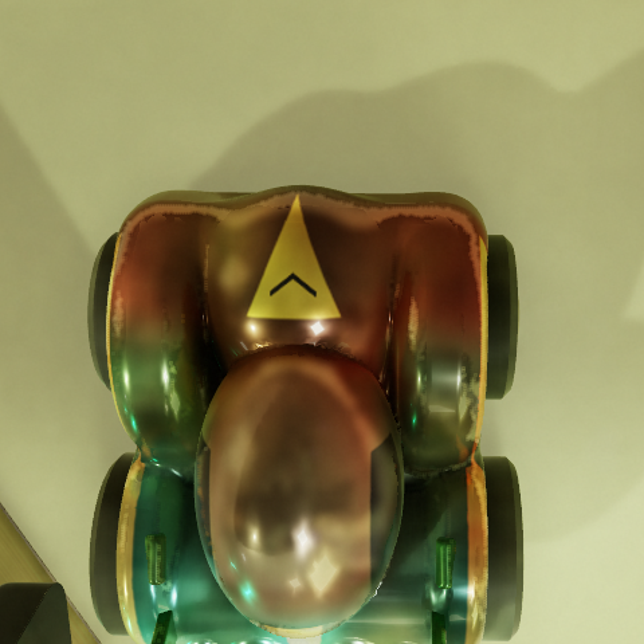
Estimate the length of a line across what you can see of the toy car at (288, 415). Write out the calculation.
Actual span: about 4.9 cm
Edge pixels: (119, 416), (484, 414)
Span in the image = sqrt((484 - 119)^2 + (416 - 414)^2) = 365 px
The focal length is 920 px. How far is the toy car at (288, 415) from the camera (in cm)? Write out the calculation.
Depth = focal length * actual span / span in the image = 920 * 4.9 / 365 = 12.4 cm
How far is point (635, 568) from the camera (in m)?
0.17
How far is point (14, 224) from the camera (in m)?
0.15
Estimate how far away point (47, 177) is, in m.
0.15
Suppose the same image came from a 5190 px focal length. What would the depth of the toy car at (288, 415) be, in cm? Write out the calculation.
Depth = focal length * actual span / span in the image = 5190 * 4.9 / 365 = 69.7 cm
